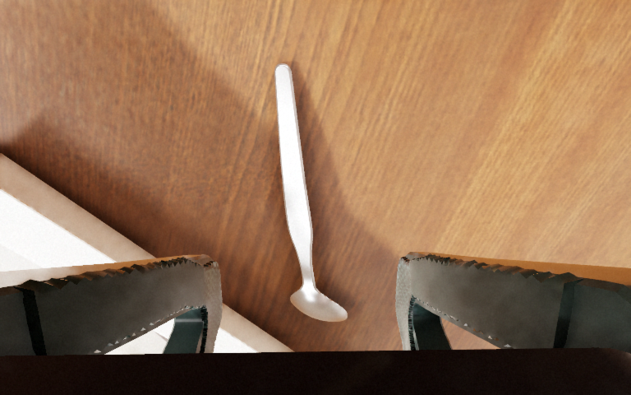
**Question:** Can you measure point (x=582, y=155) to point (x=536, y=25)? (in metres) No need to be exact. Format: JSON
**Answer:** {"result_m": 0.07}

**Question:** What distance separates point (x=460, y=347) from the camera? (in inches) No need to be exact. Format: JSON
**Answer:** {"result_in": 11}

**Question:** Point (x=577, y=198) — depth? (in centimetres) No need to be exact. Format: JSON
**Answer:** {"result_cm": 23}

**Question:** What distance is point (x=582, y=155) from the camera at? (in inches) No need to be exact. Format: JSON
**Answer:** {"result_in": 8}

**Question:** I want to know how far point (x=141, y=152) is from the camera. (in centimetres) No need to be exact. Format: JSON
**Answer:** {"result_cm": 19}

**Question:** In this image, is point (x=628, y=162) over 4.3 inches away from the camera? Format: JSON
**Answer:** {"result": true}

